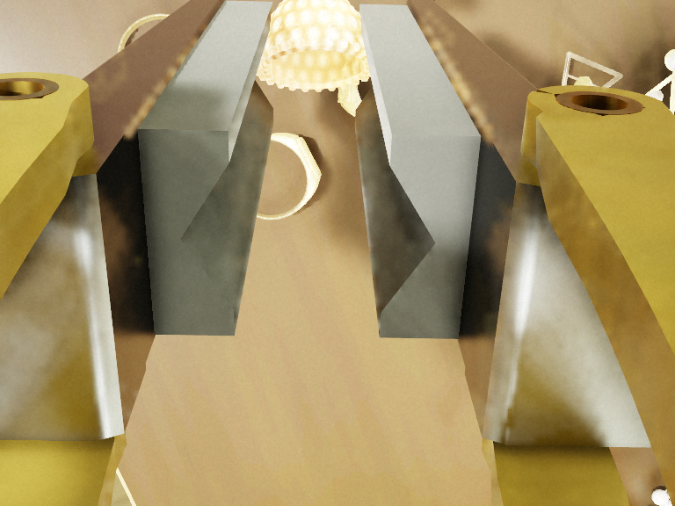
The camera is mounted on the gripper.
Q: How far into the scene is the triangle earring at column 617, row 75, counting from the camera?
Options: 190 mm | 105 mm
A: 190 mm
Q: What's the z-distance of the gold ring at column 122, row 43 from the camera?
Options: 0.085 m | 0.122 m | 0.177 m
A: 0.177 m
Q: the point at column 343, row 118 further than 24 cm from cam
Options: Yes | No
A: No
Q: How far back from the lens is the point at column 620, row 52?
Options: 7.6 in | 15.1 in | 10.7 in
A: 7.6 in
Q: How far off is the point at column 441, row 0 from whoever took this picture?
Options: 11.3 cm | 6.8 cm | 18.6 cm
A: 18.6 cm
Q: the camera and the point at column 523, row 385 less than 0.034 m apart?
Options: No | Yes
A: No
